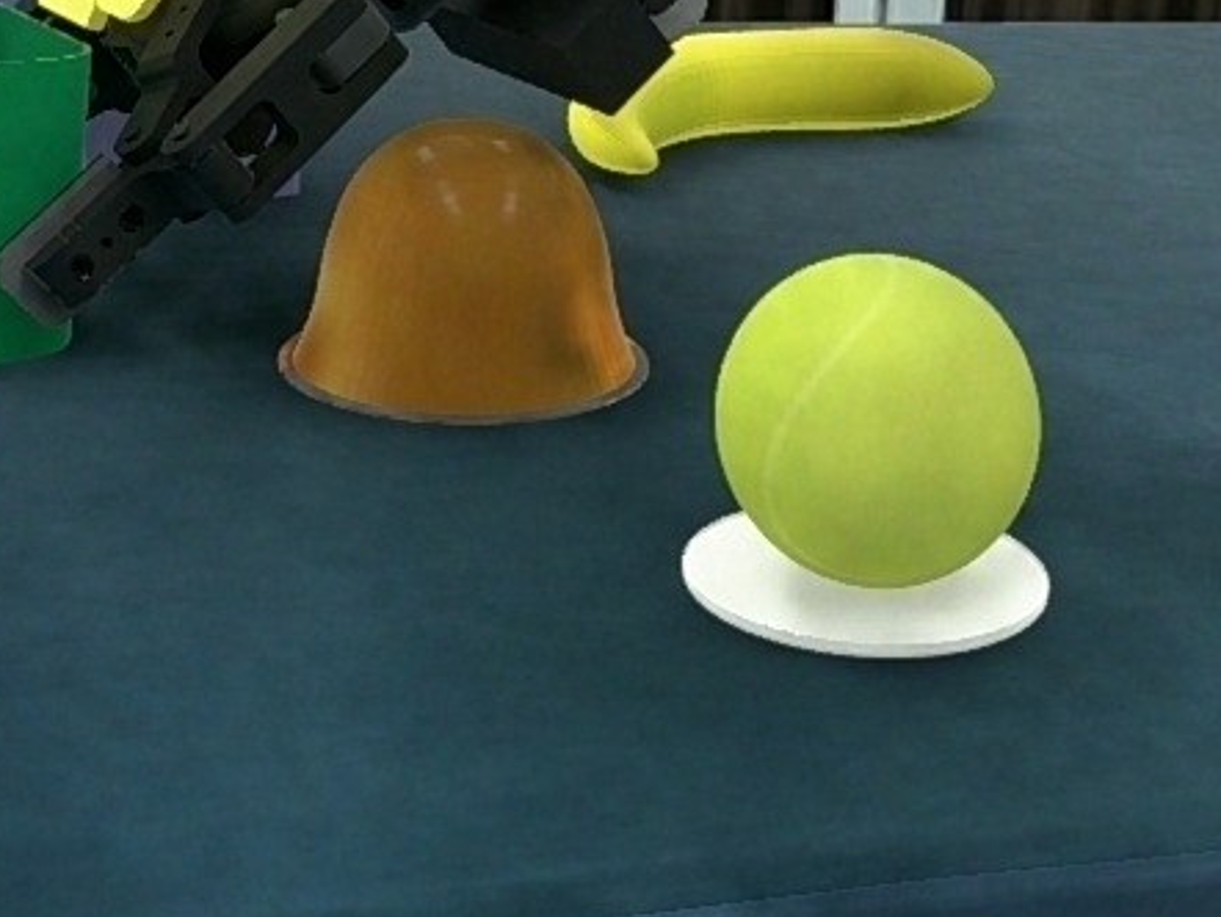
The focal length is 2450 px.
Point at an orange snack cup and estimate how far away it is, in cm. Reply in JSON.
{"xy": [506, 244], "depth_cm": 56.5}
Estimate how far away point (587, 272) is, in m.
0.580
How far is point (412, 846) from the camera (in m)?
0.377
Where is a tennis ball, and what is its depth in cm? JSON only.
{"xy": [904, 451], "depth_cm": 44.4}
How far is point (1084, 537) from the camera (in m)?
0.518
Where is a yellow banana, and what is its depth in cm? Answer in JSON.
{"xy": [799, 78], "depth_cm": 85.1}
